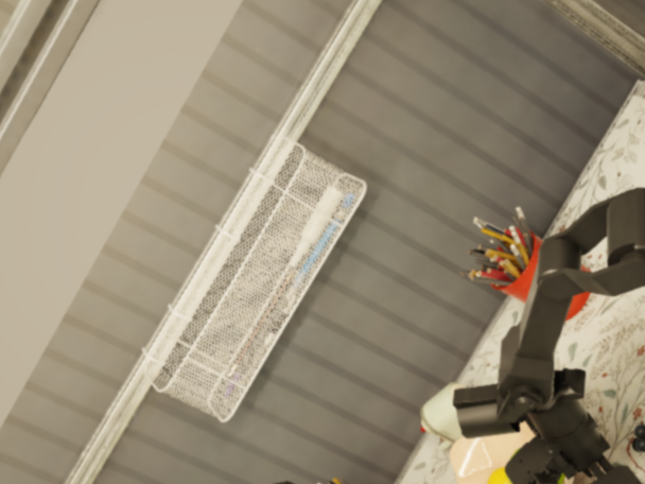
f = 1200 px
Depth check: is the point at (225,133) in front of the point at (524,476) from the camera's point of view? True or false?
False.

I'd like the distance from the camera to the point at (420,161). Reply in plain English.
The point at (420,161) sits about 6.0 feet away.

Estimate depth: the point at (349,374). Reply in plain English.
Its depth is about 6.1 feet.

How much distance separates the camera from the point at (574,3)? Reply in plain English.
Close to 5.9 feet.

